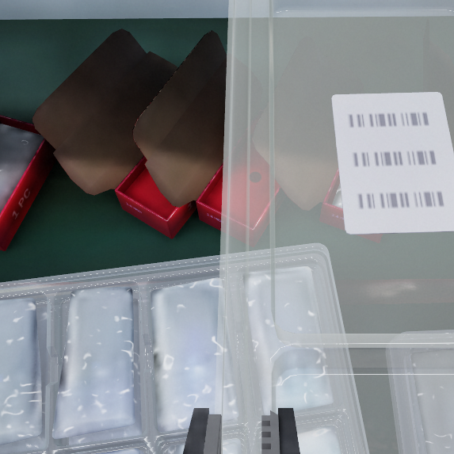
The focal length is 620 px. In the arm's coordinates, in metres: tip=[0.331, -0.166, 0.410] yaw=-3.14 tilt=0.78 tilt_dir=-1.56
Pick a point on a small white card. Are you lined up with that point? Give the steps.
Small white card: at (389, 144)
Spot straight below the gripper: below the picture
Offset right in the picture: about 0.045 m
Offset up in the picture: about 0.090 m
Picture right, in the arm's axes = (cos(yaw), sin(yaw)) = (cos(-3.14), sin(-3.14)) = (-1.000, -0.002)
Picture up, in the arm's axes = (-sin(yaw), cos(yaw)) = (0.002, -1.000)
Move = offset right * picture right + offset up * picture up = 0.045 * (-1.000, -0.002) + 0.090 * (0.002, -1.000) = (-0.045, -0.090) m
Target = tip + move = (0.331, -0.166) + (-0.045, -0.090) = (0.286, -0.256) m
Distance to move = sqrt((-0.045)^2 + (-0.090)^2) = 0.101 m
Lined up (within 0.02 m)? 0.101 >= 0.02, so no
